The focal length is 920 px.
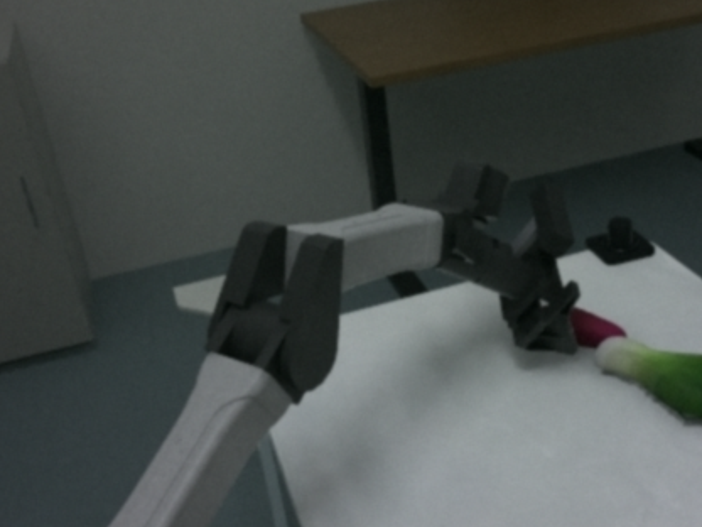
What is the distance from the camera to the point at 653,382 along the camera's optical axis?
0.96m

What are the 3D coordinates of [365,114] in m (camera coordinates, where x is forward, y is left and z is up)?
(2.613, -0.041, 0.425)

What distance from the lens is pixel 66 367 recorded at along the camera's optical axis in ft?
8.50

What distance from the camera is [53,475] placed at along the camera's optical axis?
2.19 meters

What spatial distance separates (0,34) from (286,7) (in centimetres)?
82.7

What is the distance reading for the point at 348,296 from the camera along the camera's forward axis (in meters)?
2.75

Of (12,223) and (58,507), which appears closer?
(58,507)

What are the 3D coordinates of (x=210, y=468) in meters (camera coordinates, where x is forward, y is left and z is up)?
(0.695, 0.106, -0.155)

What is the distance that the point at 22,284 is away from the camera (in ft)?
8.15

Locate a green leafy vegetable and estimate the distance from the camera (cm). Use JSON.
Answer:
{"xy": [680, 385], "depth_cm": 93.3}

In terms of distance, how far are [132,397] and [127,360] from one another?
18.7 cm

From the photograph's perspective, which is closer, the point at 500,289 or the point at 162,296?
the point at 500,289

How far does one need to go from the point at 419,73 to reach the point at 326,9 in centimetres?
74.9

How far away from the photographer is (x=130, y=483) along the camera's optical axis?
212.3 centimetres

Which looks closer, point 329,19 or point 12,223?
point 12,223

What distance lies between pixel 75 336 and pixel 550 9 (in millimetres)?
1617

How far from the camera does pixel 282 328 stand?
0.73 metres

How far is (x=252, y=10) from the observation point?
2804mm
